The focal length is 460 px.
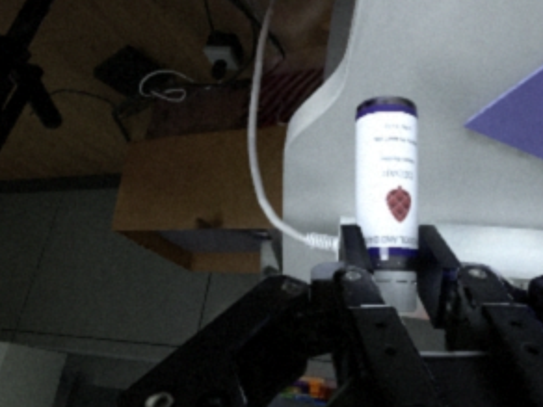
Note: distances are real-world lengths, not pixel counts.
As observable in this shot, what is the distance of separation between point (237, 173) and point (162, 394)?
115.4 cm

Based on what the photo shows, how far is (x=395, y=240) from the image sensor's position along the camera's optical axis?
15.6cm

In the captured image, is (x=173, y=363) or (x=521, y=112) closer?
(x=173, y=363)

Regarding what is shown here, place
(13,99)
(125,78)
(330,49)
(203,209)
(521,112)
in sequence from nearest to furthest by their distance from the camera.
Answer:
(521,112)
(13,99)
(330,49)
(203,209)
(125,78)

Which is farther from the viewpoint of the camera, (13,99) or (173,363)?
(13,99)

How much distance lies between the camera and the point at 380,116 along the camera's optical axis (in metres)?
0.167

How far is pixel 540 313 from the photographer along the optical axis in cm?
11.6

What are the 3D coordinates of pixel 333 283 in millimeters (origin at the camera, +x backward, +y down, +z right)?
(-125, 22, 17)

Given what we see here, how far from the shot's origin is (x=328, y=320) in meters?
0.123

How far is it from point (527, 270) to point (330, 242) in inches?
6.12

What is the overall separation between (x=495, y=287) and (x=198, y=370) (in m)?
0.079

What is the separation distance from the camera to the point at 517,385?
0.263 feet

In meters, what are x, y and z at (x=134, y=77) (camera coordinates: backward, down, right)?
(-1.432, -0.371, -0.400)

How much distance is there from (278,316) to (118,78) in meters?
1.472

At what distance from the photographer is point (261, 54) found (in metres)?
0.524

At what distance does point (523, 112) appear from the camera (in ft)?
0.738

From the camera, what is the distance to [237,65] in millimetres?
1280
